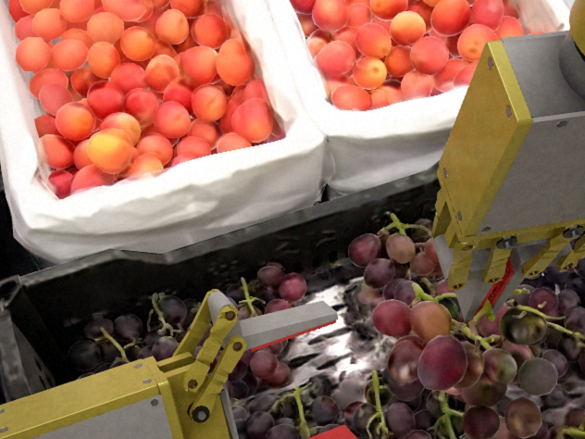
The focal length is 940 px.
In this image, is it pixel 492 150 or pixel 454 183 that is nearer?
pixel 492 150

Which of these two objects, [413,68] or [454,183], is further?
[413,68]

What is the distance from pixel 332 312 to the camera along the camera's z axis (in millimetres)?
561

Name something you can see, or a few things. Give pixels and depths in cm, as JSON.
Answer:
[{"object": "apricot", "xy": [374, 41], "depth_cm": 94.4}]

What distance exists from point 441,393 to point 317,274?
0.20 meters

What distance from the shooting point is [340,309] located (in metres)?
0.87

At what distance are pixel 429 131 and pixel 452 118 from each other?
0.080ft

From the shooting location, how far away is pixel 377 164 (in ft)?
3.08

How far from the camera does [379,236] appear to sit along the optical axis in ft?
2.87

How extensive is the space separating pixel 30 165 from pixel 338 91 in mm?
292

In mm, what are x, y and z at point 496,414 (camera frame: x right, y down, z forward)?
(120, 114, 541)

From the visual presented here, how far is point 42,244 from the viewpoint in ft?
2.81

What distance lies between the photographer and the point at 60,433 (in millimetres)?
508

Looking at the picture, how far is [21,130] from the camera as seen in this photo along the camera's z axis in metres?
0.89

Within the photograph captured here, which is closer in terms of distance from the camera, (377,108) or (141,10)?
(377,108)

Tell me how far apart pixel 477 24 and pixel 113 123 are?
373 mm

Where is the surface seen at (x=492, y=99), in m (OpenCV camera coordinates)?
(0.078, -0.047, 0.365)

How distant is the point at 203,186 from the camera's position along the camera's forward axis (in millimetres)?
858
